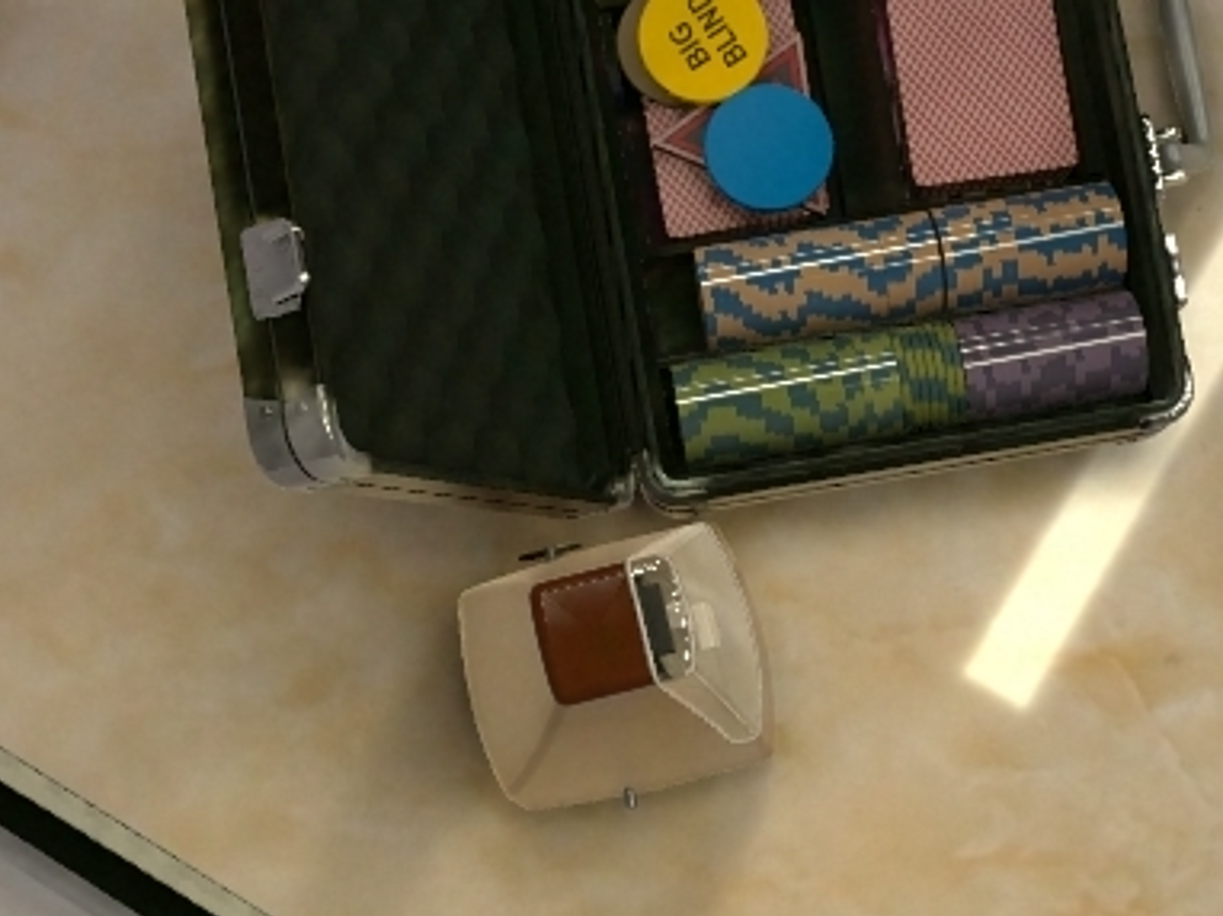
What width must the gripper clear to close on the blue round disc at (757, 145)?
5 cm
Which one's nearer, the metronome at (533, 687) or the blue round disc at (757, 145)?
Options: the metronome | the blue round disc
the metronome
Determine the distance from the metronome at (533, 687) to the blue round disc at (757, 145).
Options: 26 cm | 39 cm
26 cm
